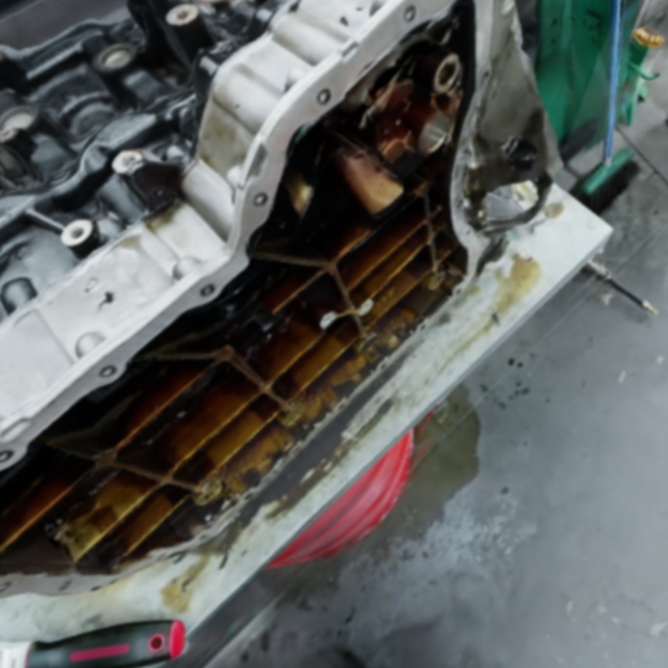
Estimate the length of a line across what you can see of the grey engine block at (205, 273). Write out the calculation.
Physical size ≈ 40.3 cm
Endpoints: (2, 45), (333, 417)
Size in the image = √((333 - 2)² + (417 - 45)²) = 498 px
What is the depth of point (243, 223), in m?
0.248
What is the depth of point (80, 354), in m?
0.248
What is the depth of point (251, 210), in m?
0.246
